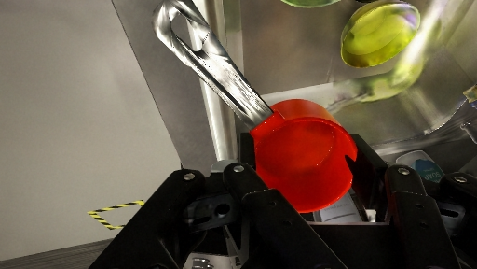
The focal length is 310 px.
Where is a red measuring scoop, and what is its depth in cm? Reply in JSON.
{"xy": [298, 133], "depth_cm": 17.8}
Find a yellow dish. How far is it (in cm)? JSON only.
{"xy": [384, 26], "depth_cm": 49.0}
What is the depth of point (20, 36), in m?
1.185
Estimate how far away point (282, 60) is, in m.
0.520
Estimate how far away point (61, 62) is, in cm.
131.1
